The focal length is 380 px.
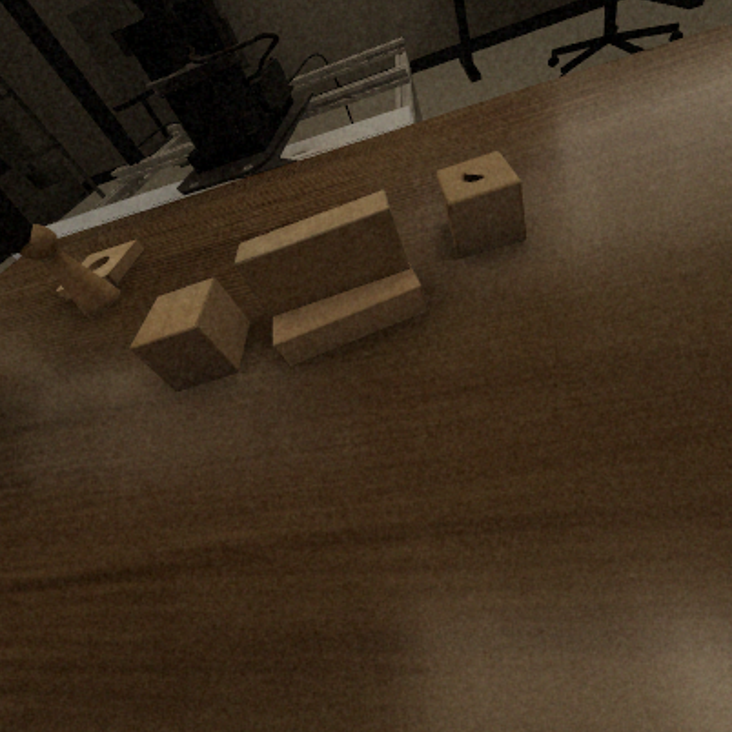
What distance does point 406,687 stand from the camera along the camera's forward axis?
0.308 feet

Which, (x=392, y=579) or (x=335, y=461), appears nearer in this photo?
(x=392, y=579)

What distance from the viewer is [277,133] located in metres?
0.398

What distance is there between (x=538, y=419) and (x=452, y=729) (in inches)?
2.58

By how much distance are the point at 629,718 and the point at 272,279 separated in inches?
5.44

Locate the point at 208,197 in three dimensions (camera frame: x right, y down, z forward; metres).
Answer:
(-0.139, -0.156, 0.316)

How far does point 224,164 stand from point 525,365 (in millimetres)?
405

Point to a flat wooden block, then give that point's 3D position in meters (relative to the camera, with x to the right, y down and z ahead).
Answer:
[385, 306], at (0.007, -0.026, 0.142)

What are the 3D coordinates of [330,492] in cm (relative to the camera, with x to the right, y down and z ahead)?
(-1.0, 3.2, 12.3)

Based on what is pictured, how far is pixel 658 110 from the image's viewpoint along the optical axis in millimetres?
173

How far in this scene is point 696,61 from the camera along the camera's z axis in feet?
0.615

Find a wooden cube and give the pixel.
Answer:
(192, 321)

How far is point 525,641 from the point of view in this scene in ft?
0.295

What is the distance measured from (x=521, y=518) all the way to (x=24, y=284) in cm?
41.3

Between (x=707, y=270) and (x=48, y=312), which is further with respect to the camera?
(x=48, y=312)

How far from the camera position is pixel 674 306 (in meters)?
0.114

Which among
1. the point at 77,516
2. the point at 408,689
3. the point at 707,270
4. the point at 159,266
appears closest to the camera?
the point at 408,689

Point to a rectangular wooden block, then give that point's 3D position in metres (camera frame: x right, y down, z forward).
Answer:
(288, 274), at (-0.029, -0.038, 0.140)

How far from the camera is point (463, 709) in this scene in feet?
0.292

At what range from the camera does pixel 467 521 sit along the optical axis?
0.105 meters
